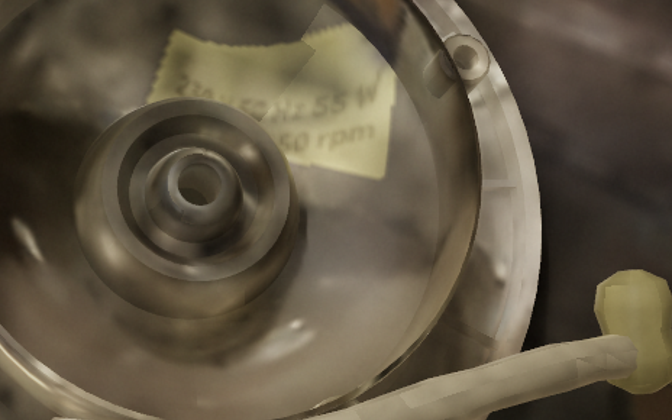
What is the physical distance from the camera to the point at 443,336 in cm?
21.7

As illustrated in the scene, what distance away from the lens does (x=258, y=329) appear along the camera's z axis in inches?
8.49

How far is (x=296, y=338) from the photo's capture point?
0.704 feet

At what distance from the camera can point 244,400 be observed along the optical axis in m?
0.207

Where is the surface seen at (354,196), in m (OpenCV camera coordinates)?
(0.003, -0.002, 0.225)

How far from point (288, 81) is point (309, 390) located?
0.055 meters

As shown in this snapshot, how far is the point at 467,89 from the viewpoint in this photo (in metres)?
0.209

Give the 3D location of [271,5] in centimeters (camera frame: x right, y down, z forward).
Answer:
(-1.1, -3.6, 22.6)

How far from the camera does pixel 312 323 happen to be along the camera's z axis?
0.709ft

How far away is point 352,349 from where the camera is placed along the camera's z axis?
0.698ft

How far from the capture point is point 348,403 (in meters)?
0.187

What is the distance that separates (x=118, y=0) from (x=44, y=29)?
0.014 metres

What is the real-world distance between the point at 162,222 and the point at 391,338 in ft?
0.137

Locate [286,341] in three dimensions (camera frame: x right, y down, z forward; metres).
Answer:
(-0.008, 0.022, 0.214)

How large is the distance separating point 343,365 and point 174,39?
6.4 cm

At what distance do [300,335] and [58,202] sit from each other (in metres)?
0.046

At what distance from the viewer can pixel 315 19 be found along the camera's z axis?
0.226 m
